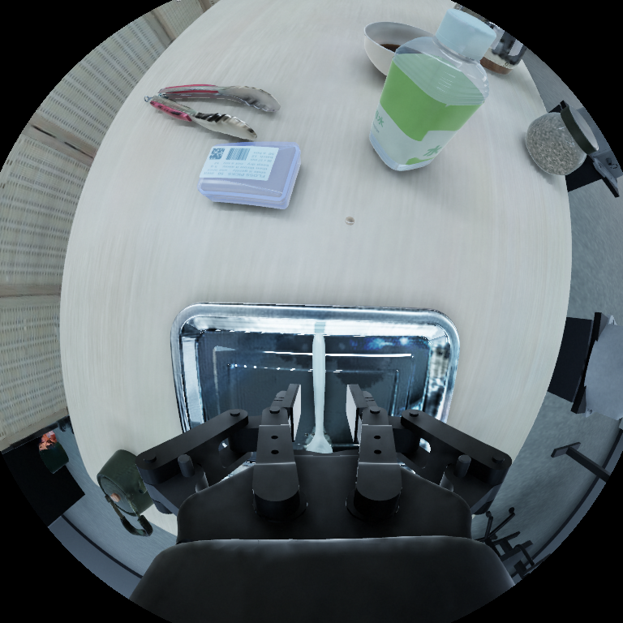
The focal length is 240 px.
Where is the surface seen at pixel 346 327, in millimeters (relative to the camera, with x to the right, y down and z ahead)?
(28, 13, 186)

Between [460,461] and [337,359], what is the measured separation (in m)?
0.142

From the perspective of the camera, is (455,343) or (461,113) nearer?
(461,113)

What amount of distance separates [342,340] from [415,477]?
0.469 feet

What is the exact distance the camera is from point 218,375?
0.662ft

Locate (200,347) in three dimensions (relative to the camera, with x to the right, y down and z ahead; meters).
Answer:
(-0.104, 0.034, 0.202)

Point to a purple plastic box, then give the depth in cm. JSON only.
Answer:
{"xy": [271, 167], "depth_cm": 15.9}

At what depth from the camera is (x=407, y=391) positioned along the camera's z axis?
196 millimetres

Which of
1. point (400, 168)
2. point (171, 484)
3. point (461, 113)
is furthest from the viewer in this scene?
point (400, 168)

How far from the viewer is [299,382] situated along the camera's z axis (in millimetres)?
200

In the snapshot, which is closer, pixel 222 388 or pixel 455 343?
pixel 455 343

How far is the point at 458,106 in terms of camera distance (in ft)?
0.278

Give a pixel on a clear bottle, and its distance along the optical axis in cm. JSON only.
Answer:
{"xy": [428, 104], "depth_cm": 9.1}

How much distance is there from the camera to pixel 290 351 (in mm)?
198

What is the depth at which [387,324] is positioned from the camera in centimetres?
18.1

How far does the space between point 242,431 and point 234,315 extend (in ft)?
0.350

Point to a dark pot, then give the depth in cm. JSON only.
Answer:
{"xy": [122, 472], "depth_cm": 18.1}

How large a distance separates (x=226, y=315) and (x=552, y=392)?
0.523m

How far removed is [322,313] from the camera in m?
0.180

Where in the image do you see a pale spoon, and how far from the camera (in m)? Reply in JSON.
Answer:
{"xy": [317, 351], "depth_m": 0.193}

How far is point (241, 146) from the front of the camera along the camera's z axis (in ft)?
0.523
